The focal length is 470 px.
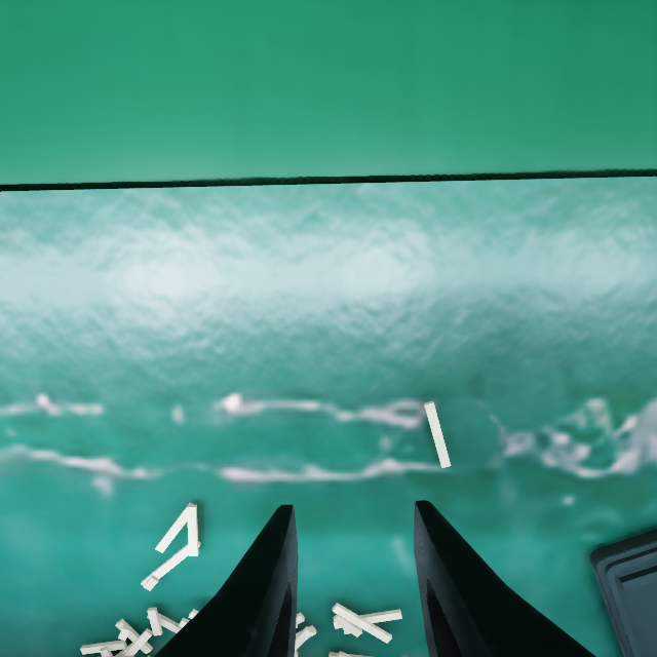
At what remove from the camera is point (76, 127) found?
0.134 meters

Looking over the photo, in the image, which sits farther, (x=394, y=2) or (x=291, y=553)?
(x=394, y=2)

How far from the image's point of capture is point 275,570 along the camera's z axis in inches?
3.00

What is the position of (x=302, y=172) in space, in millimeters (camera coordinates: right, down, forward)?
(-8, -45, 137)

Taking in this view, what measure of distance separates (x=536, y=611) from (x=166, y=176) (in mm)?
134

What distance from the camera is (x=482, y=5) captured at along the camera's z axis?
12.5 cm

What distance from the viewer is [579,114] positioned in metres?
0.132

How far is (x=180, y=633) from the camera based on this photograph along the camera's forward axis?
0.061 metres

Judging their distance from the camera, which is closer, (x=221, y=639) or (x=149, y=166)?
(x=221, y=639)

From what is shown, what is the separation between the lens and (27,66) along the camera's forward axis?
13.0 centimetres

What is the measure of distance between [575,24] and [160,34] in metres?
0.111

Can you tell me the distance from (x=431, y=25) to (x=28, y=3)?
0.108m

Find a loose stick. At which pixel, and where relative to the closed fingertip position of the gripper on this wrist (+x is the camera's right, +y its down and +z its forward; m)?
(432, 418), offset (0.025, -0.016, 0.038)

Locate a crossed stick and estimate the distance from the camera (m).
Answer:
(365, 623), 0.162 m

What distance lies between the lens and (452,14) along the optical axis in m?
0.126

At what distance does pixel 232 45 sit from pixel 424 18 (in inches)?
2.04

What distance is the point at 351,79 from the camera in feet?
0.427

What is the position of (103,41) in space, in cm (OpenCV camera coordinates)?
(-6.1, -7.8, 12.8)

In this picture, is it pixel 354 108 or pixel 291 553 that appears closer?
pixel 291 553
